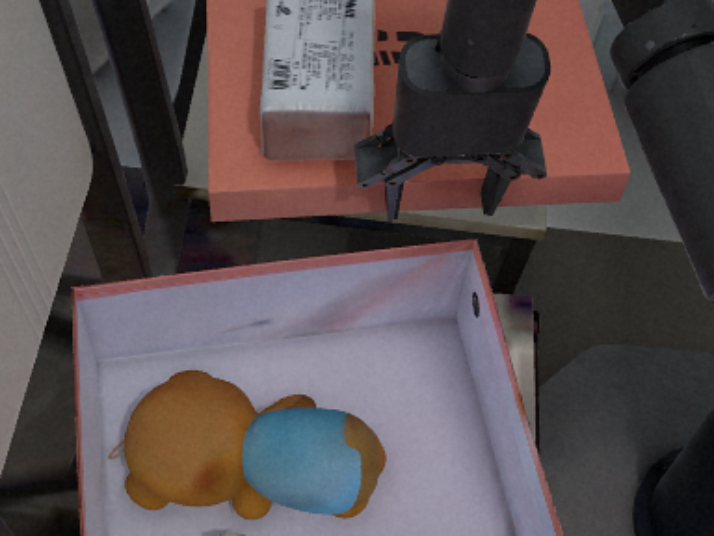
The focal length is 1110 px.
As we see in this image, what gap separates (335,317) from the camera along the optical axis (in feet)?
3.112

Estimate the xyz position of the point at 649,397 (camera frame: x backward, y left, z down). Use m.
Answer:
(-1.386, -0.367, 0.162)

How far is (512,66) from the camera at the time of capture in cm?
64.4

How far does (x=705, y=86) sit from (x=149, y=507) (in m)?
0.547

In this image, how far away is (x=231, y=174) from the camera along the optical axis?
2.753 feet

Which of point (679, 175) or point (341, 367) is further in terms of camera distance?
point (341, 367)

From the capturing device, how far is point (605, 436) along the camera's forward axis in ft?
4.423

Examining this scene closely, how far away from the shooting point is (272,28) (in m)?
0.855

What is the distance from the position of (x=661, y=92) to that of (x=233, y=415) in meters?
0.460

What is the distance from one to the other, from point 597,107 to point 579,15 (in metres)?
0.108

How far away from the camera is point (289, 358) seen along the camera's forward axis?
3.119 feet

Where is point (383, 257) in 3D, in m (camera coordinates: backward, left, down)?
(-0.890, -0.022, -0.008)

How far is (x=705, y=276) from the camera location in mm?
479

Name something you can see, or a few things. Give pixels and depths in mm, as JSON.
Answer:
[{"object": "brown plush bear", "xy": [331, 458], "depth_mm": 815}]

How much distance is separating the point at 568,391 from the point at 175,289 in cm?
66.4

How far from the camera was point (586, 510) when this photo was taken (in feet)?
4.228

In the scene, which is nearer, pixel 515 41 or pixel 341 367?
pixel 515 41

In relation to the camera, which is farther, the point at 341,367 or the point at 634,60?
the point at 341,367
